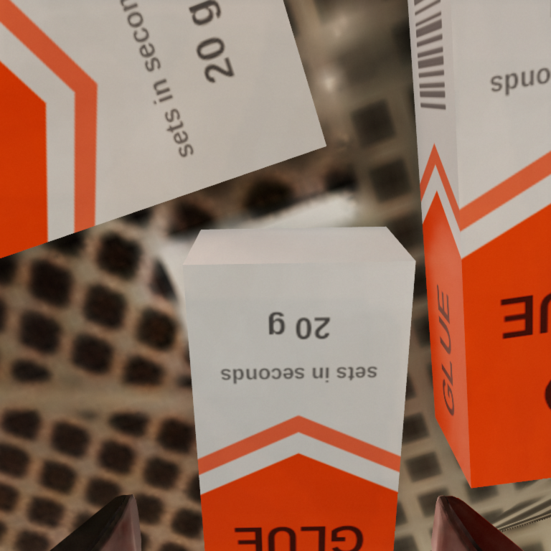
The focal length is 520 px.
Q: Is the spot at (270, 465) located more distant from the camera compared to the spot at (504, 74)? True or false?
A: True
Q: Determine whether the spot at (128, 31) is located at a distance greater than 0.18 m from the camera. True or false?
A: False
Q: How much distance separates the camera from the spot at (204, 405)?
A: 0.093 m
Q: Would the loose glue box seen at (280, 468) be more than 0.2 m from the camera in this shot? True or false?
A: False
